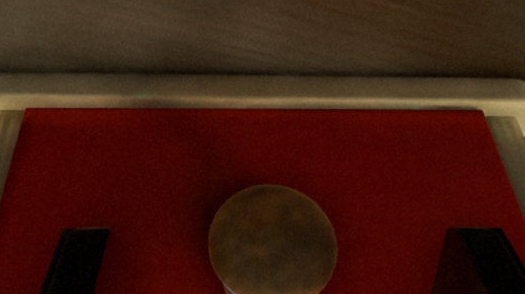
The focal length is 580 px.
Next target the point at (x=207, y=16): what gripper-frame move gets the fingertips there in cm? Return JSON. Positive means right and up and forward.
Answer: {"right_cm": -1.3, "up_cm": 1.9, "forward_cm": 5.9}
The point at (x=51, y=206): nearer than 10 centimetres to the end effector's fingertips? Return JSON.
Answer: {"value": true}
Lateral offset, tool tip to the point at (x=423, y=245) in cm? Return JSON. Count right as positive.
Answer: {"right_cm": 3.3}
